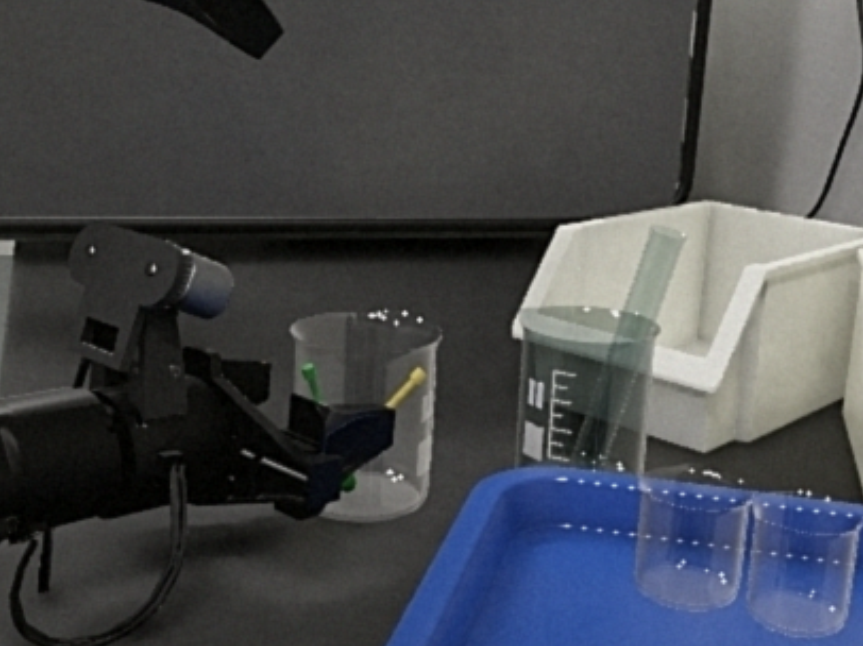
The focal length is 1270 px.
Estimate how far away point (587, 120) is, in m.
1.266
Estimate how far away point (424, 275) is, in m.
1.202
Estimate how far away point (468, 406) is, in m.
0.840
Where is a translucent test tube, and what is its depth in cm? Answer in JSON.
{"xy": [638, 321], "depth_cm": 68.6}
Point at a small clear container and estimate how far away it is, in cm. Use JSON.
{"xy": [683, 498], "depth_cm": 60.9}
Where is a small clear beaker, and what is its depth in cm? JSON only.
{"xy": [789, 549], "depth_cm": 54.6}
